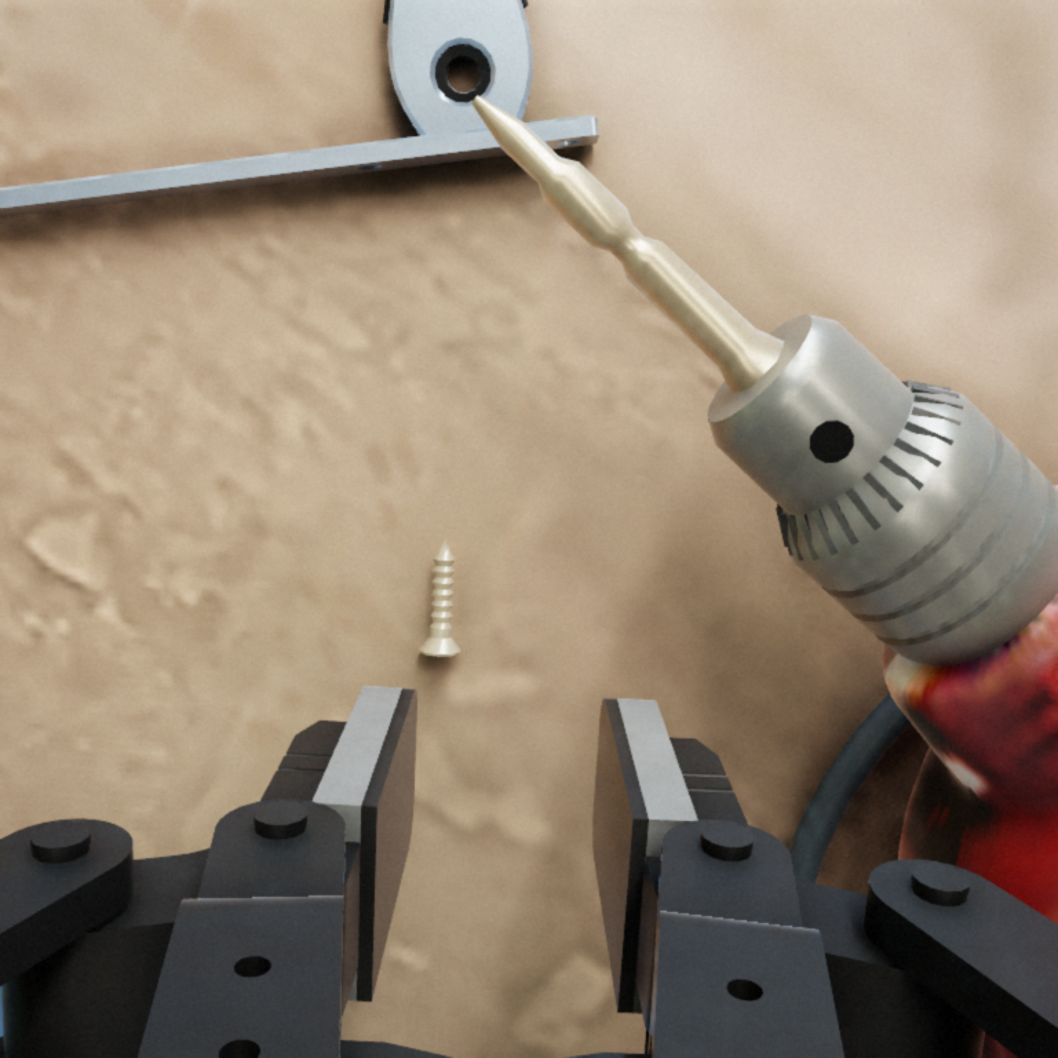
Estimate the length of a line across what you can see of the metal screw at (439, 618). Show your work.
True span ~ 1.7 cm
Edge pixels: (439, 551), (439, 657)
Span in the image = 657 - 551 = 106 px
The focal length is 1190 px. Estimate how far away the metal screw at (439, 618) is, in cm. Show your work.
Depth = focal length * true span / span in the image = 1190 * 1.7 / 106 = 19.1 cm
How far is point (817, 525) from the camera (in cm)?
14.8
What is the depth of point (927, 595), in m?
0.147
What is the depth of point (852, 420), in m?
0.142
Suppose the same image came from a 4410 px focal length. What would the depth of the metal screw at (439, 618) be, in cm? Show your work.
Depth = focal length * true span / span in the image = 4410 * 1.7 / 106 = 70.7 cm
